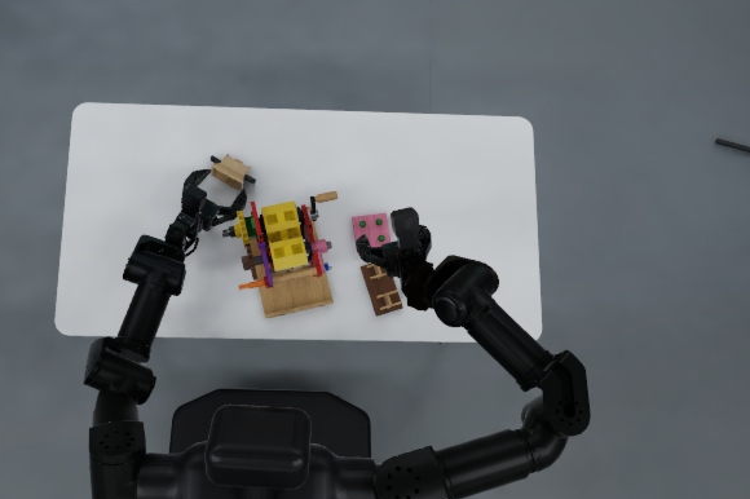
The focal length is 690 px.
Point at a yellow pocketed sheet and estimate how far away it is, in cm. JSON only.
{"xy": [289, 247], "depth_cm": 152.4}
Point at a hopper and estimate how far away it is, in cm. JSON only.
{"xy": [226, 175], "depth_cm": 170.3}
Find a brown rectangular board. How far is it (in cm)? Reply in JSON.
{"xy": [378, 281], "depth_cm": 171.1}
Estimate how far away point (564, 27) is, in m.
2.764
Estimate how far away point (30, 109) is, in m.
2.585
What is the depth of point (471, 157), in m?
1.796
